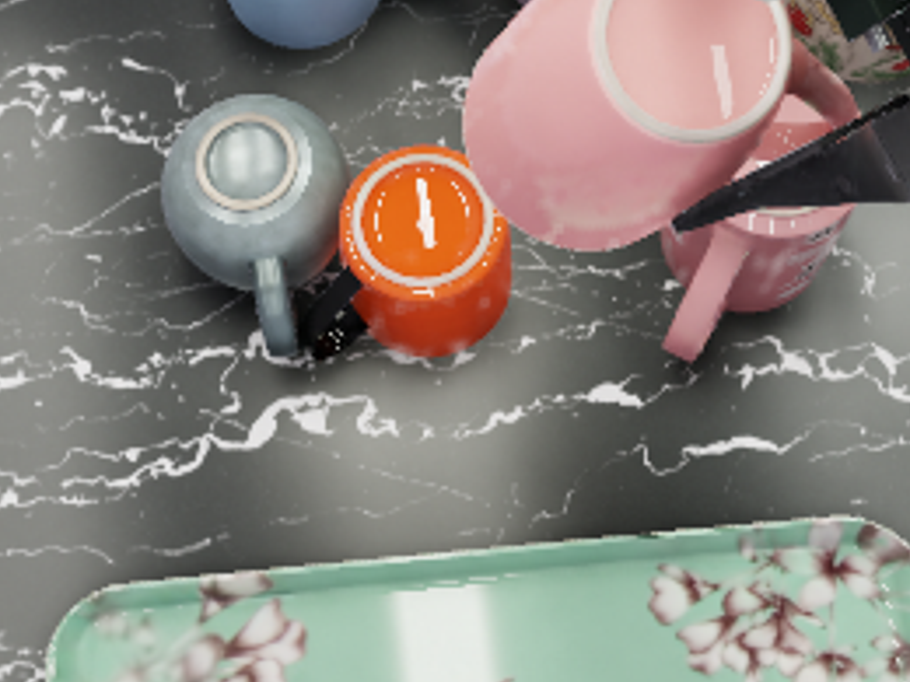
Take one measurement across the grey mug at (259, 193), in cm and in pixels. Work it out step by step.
True size ≈ 10.0 cm
Endpoints: (196, 117), (322, 269)
Size in pixels = √((322 − 196)² + (269 − 117)²) = 197 px
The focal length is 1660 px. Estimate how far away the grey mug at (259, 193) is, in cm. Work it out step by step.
Distance = focal length × true size ÷ size in pixels = 1660 × 10.0 ÷ 197 = 84.3 cm
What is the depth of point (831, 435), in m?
0.85
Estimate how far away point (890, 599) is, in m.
0.82
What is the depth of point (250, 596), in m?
0.84
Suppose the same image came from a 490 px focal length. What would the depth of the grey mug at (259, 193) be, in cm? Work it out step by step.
Distance = focal length × true size ÷ size in pixels = 490 × 10.0 ÷ 197 = 24.9 cm
